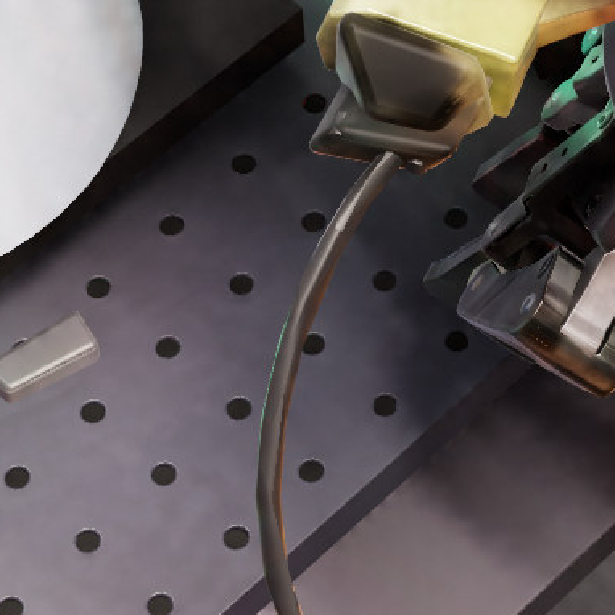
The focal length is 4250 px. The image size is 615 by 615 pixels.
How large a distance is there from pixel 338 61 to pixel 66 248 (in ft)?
0.77

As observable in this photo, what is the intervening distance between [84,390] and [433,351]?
0.09 m

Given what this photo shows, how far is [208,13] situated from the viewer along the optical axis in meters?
1.06

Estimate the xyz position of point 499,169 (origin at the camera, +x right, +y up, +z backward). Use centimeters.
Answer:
(4.7, 3.3, -103.2)

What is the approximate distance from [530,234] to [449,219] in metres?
0.09

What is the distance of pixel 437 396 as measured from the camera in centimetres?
103.9

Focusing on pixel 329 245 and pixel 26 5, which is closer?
pixel 329 245

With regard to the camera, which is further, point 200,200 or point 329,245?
point 200,200

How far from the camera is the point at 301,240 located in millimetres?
1064

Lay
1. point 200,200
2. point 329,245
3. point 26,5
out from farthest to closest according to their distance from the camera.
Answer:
point 200,200 > point 26,5 > point 329,245

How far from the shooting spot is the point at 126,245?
106.6cm

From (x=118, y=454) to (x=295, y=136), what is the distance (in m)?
0.10

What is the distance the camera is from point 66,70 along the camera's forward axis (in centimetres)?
101.3

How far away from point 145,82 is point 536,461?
13.4 centimetres

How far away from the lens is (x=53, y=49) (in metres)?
1.00

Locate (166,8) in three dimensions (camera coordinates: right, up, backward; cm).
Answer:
(-3.5, 7.5, -106.1)

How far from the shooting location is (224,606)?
3.319 ft

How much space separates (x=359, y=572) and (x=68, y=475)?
7.5 cm

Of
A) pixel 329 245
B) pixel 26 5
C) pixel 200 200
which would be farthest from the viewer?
pixel 200 200

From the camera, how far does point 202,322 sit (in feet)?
3.46

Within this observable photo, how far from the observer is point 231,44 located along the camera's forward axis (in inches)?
41.52

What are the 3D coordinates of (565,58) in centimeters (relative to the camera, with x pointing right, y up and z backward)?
(6.6, 6.3, -108.2)
